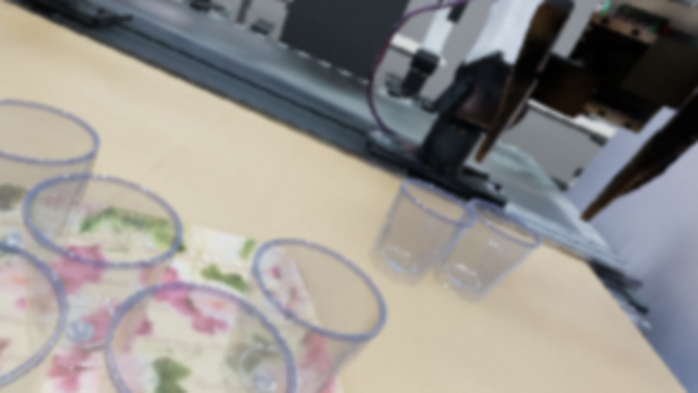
Operator: What distance is point (372, 20) from the camera at? Give it in centimeters.
Robot: 208.0
Operator: Is it point (53, 98) or point (344, 174) that's closer to the camera?
Robot: point (53, 98)
Operator: Need depth of point (311, 8) from the camera. Give it in centimeters.
Robot: 203.0
Operator: How far does point (311, 8) sit from point (372, 20)? Give it in centimeters.
Robot: 26.5
Operator: Which one is closer up, point (516, 349) or point (658, 342)?
Robot: point (516, 349)
Operator: What's the range from the camera to point (36, 20)? Give it in centimeters.
Robot: 56.4
